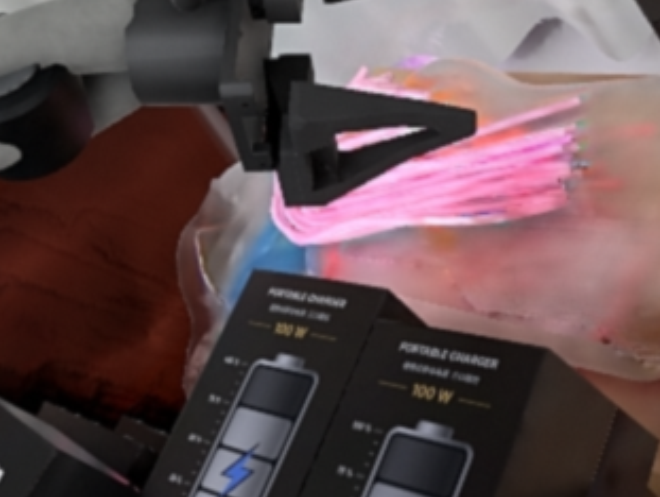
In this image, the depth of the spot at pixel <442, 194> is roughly 81.5 centimetres.
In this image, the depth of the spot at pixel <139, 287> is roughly 170.7 centimetres.
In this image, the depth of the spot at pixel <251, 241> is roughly 90.8 centimetres.
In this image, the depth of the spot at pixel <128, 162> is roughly 188.5 centimetres.
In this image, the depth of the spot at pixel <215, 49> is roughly 48.3 centimetres.
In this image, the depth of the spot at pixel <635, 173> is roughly 78.2 centimetres.
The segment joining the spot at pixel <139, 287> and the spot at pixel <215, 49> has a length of 125.3 centimetres.
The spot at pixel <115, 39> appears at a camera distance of 48.6 centimetres.
